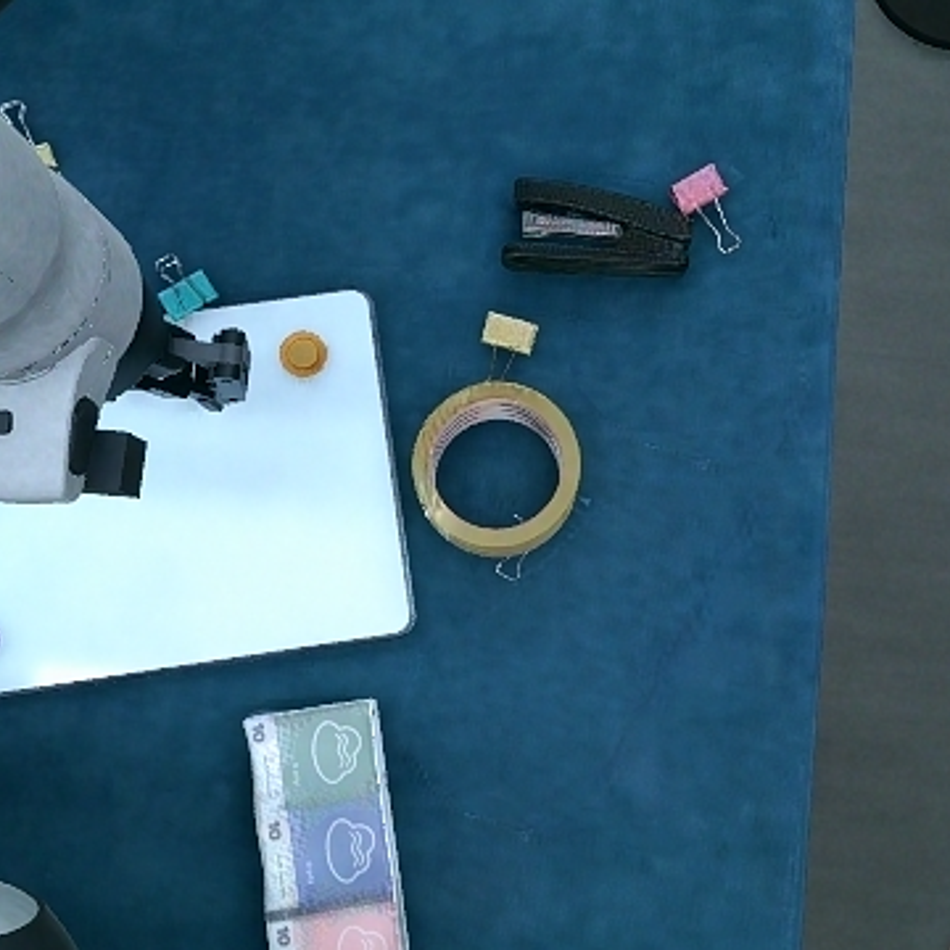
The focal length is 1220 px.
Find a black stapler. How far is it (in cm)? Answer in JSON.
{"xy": [653, 254], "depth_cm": 76.4}
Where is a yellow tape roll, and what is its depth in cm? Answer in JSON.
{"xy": [486, 405], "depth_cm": 73.4}
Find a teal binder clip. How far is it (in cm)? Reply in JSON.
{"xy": [191, 302], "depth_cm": 76.7}
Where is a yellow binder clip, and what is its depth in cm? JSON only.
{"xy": [510, 333], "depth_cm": 77.3}
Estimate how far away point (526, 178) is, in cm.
77.3
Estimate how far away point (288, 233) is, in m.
0.79
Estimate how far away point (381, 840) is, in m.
0.69
